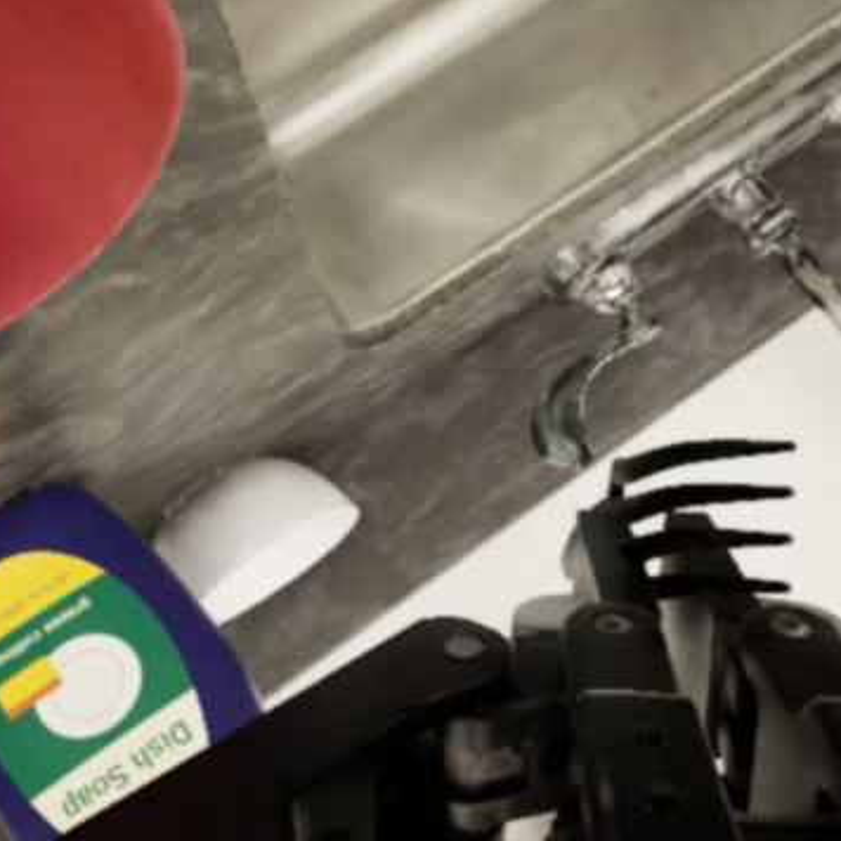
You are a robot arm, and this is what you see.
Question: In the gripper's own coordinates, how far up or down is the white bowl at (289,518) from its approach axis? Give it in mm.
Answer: 124 mm down.

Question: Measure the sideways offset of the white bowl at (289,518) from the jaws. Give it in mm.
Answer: 116 mm left.

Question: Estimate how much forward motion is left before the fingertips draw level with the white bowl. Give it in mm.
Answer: 311 mm.

